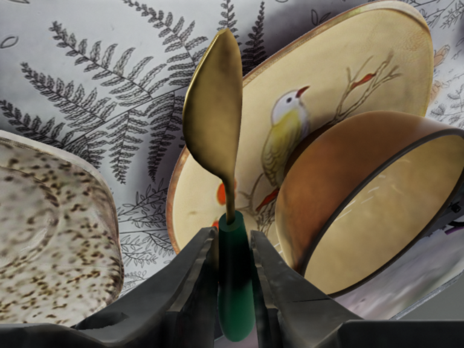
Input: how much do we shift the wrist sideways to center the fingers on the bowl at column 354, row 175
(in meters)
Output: Around 0.058 meters to the right.
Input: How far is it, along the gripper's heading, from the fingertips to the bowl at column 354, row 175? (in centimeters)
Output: Still 4.7 centimeters.
